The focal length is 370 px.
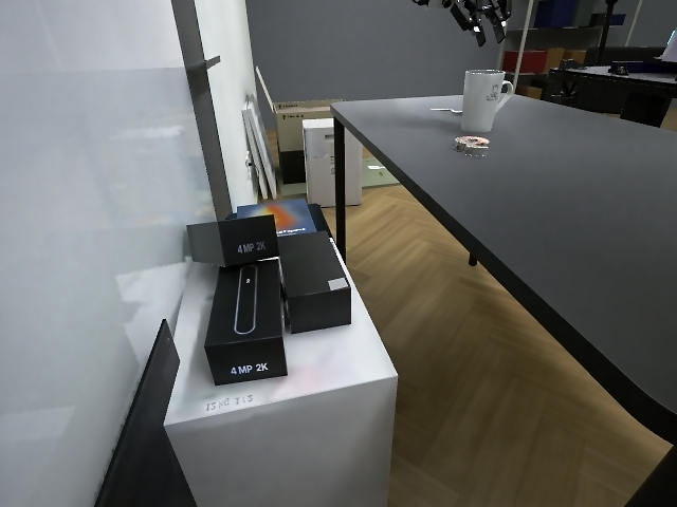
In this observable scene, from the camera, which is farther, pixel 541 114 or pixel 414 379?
pixel 414 379

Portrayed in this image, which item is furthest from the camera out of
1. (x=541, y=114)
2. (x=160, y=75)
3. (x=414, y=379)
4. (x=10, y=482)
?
(x=414, y=379)

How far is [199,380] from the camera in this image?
1.734ft

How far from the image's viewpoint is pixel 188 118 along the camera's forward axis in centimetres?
89.3

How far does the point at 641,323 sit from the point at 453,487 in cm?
79.2

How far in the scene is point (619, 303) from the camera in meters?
0.34

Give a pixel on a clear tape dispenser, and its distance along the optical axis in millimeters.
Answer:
[472, 146], 731 millimeters

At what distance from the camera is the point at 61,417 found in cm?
32.6

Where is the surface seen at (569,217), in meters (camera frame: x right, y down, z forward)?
(0.301, -0.048, 0.488)

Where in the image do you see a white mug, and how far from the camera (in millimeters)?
(486, 80), 822 millimeters

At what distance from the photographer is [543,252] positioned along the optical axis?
1.354 ft

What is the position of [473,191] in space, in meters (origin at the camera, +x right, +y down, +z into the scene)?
(0.206, -0.094, 0.571)

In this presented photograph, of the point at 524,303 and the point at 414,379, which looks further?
the point at 414,379

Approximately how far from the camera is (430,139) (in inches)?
33.11

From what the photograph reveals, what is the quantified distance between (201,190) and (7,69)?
655 mm

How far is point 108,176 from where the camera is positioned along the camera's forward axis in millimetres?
456

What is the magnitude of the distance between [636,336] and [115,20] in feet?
2.34

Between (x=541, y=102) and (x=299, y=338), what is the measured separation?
44.65 inches

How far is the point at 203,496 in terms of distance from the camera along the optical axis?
563 mm

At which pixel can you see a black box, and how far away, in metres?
(307, 304), 0.581 metres
